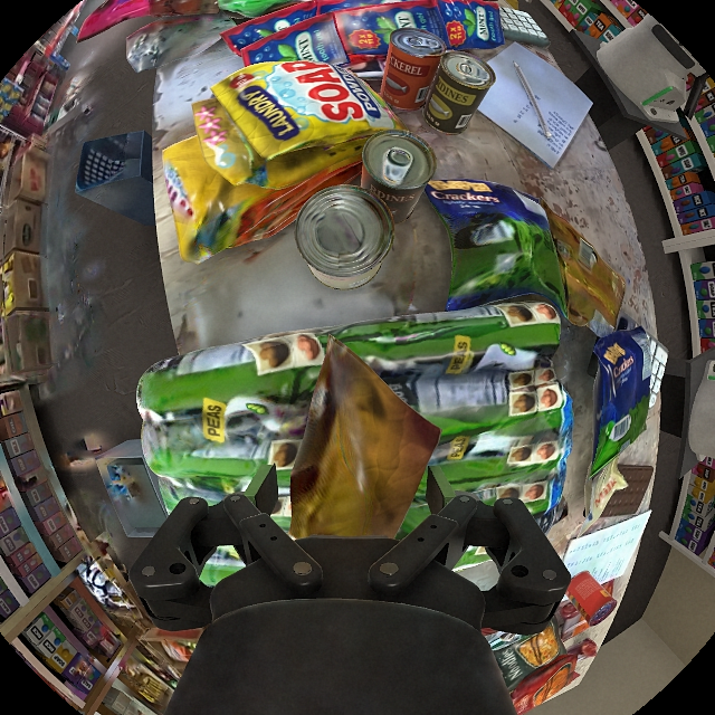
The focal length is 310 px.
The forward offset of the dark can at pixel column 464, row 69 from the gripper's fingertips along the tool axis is 3.7 centimeters.
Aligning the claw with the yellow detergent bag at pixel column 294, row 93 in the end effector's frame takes 4.4 centimeters to the left and 26.6 centimeters up.
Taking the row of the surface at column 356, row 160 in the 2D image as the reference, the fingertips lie below it.
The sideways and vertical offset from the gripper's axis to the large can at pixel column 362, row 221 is 0.7 centimeters to the right and 16.4 centimeters up.
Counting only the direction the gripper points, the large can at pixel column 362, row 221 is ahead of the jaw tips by 4.8 centimeters.
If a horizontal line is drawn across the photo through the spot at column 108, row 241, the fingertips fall below it.
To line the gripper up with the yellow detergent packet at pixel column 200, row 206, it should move 12.5 centimeters to the left and 19.0 centimeters up.
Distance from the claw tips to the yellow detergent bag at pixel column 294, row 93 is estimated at 27.0 centimeters.
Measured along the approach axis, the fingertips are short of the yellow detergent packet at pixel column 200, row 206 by 5.2 centimeters.
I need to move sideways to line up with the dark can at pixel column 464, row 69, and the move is 10.0 centimeters to the right.
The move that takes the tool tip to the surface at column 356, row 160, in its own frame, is 0.3 centimeters to the right, 23.3 centimeters up and 7.4 centimeters forward.
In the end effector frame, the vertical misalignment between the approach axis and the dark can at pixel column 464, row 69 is 32.8 centimeters up.
